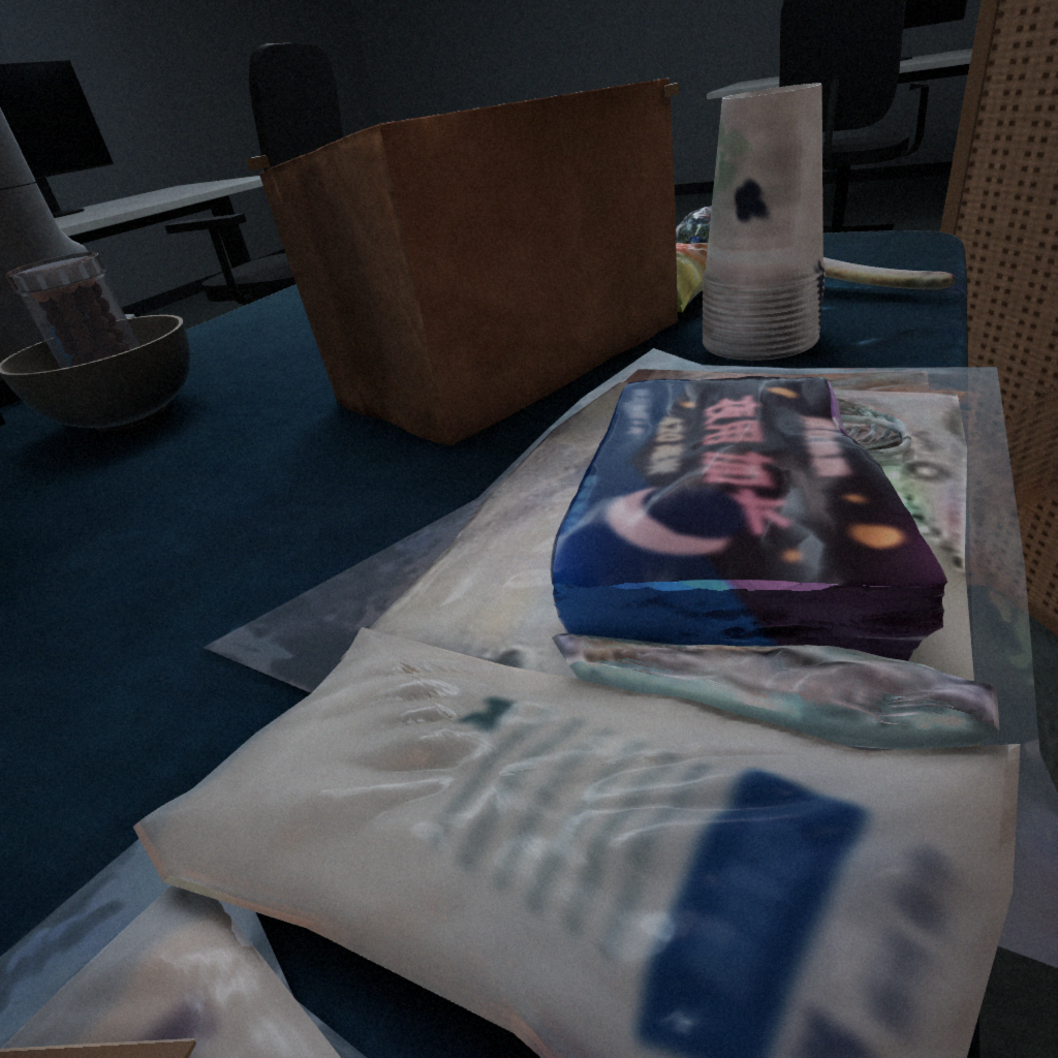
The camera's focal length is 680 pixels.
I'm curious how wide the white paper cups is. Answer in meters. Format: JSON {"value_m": 0.064}
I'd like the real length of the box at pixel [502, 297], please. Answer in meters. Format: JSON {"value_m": 0.256}
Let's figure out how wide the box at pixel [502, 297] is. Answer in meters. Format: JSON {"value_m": 0.160}
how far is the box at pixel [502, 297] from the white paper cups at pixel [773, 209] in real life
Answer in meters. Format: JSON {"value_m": 0.163}
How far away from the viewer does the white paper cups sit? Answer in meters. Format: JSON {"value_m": 0.389}
